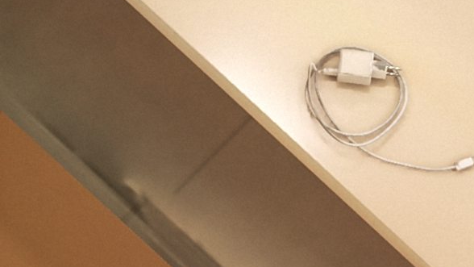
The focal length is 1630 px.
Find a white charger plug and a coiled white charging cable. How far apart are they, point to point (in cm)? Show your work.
White charger plug: at (354, 68), depth: about 190.7 cm
Coiled white charging cable: at (326, 71), depth: about 191.4 cm
Difference in the image plane: about 3.2 cm
Depth difference = 191.4 - 190.7 = 0.7 cm
Distance = sqrt(difference in the image plane^2 + depth difference^2) = sqrt(3.2^2 + 0.7^2) = 3.3 cm
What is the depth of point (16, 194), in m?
2.07
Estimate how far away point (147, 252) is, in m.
2.06
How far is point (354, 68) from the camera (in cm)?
190.7
